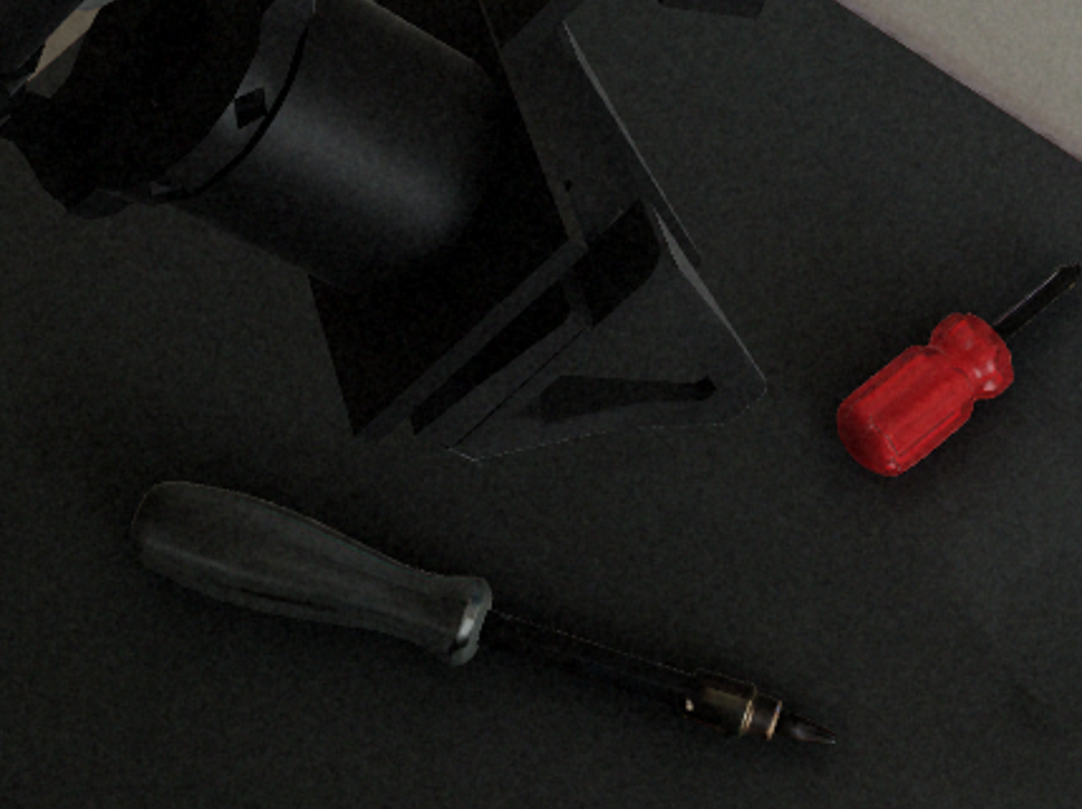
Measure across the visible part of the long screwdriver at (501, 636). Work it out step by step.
Actual span ≈ 16.7 cm
Opposite edges: (133, 514), (774, 727)
Span in pixels = √((774 − 133)² + (727 − 514)²) = 675 px
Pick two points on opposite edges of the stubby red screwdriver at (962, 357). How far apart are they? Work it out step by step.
Actual span ≈ 2.4 cm
Opposite edges: (936, 325), (993, 395)
Span in pixels = √((993 − 936)² + (395 − 325)²) = 90 px
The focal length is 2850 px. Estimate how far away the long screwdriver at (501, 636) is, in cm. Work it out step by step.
Distance from the camera = focal length × actual span / span in pixels = 2850 × 16.7 / 675 = 70.5 cm
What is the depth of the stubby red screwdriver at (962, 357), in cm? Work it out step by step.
Distance from the camera = focal length × actual span / span in pixels = 2850 × 2.4 / 90 = 76.0 cm
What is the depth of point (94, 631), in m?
0.71
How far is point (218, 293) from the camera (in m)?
0.77
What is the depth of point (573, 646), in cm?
70.6
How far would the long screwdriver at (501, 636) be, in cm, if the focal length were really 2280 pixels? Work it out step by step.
Distance from the camera = focal length × actual span / span in pixels = 2280 × 16.7 / 675 = 56.4 cm
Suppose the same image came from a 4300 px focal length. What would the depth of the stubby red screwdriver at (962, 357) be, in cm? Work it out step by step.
Distance from the camera = focal length × actual span / span in pixels = 4300 × 2.4 / 90 = 114.7 cm
